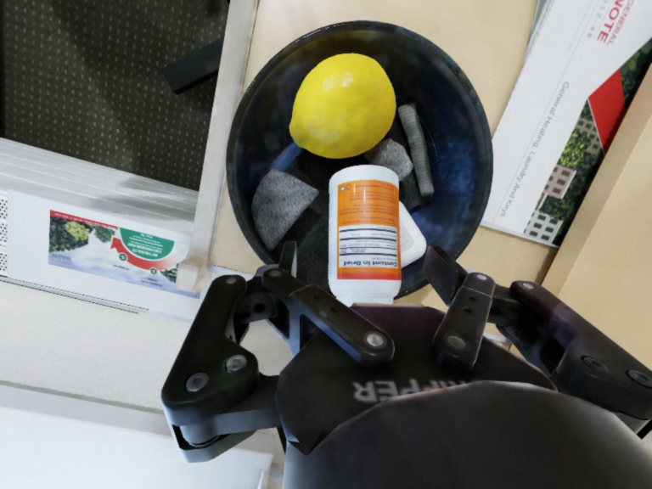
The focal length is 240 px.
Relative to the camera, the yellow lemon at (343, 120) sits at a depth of 15.0 cm.
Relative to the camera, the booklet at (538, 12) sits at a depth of 20.4 cm.
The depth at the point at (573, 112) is 22.0 cm.
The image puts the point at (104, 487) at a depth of 19.9 cm.
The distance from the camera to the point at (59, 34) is 77.6 cm.
